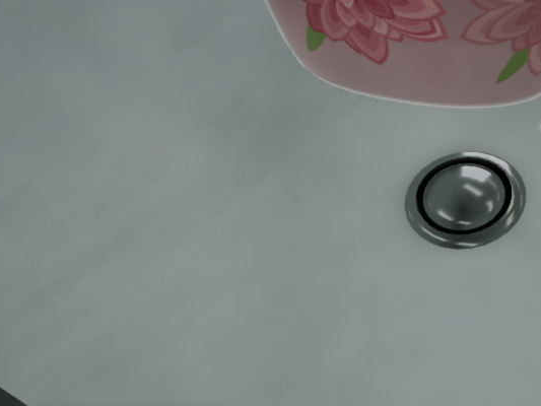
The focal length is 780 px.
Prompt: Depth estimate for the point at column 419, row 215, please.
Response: Approx. 16.8 inches.

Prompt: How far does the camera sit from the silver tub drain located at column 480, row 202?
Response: Approx. 16.3 inches.

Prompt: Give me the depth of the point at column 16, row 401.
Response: Approx. 7.2 inches.

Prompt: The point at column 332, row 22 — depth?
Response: Approx. 7.8 inches.

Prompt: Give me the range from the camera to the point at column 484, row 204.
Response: Approx. 16.2 inches.

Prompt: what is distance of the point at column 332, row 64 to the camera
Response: Approx. 8.5 inches.

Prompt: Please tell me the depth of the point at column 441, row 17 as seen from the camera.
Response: Approx. 7.1 inches.

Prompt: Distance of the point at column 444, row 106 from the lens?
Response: Approx. 8.3 inches.

